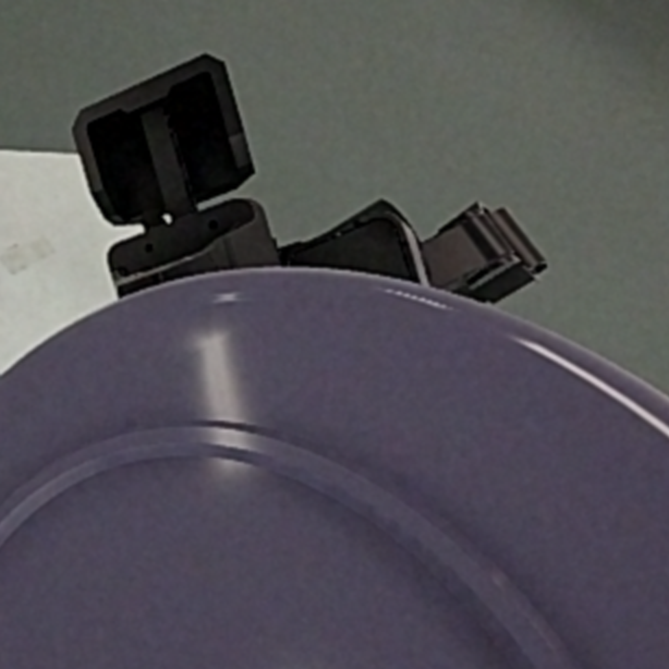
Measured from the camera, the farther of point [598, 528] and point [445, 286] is point [445, 286].
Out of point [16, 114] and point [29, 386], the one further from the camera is point [16, 114].
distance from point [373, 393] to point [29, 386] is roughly 6.5 cm
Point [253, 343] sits 7.3 cm from the camera.
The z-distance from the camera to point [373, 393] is 6.8 cm.
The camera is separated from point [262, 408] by 6.9 cm.
